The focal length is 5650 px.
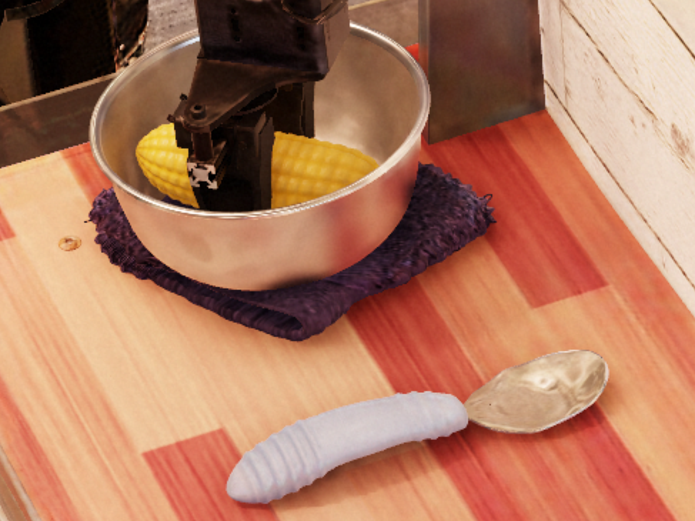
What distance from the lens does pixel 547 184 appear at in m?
1.998

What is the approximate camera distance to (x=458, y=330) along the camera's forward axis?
1939mm

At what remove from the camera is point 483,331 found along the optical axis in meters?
1.937

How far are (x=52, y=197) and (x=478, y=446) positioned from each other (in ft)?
0.696

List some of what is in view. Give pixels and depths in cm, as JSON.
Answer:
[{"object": "spoon", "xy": [256, 474], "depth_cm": 187.2}]

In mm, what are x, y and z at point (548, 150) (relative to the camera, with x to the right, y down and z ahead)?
(72, -39, 2013)

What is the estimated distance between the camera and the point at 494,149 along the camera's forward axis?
2.016m

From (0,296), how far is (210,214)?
0.358 ft

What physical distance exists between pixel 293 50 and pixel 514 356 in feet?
0.428

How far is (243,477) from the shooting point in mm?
1875

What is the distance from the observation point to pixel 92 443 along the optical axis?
1908 millimetres

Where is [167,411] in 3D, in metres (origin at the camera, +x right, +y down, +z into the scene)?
(-0.061, 0.051, 1.918)

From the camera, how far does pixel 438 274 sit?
77.31 inches

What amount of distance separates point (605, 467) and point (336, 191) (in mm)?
130

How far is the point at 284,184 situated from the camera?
6.361 ft
